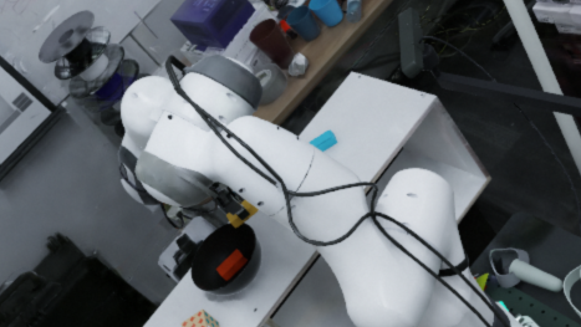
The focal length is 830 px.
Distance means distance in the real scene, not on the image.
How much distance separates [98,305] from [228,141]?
5.675 feet

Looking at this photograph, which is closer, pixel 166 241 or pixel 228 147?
pixel 228 147

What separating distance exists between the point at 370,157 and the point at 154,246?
4.424 ft

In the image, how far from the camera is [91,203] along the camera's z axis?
108.61 inches

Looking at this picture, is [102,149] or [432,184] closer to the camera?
[432,184]

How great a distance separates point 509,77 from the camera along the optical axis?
2963 mm

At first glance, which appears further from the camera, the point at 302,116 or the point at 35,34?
the point at 302,116

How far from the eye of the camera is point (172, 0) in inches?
104.86

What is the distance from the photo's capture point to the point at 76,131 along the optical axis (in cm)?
264.4

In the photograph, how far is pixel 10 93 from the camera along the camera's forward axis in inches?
97.14

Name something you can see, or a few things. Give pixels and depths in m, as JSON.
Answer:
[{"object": "black bowl", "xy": [217, 243], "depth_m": 1.856}, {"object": "purple box", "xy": [217, 24], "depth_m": 2.285}, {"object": "filament spool", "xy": [95, 98], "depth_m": 2.431}]

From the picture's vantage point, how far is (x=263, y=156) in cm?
103.1

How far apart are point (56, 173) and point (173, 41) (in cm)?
57.1

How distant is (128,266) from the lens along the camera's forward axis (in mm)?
2920

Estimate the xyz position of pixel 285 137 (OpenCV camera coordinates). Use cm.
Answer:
(-0.6, -3.3, 105.5)

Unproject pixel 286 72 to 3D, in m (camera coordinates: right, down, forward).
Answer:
(-0.011, -0.258, 2.341)

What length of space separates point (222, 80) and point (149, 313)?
5.871 ft

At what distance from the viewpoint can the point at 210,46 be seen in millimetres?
2369
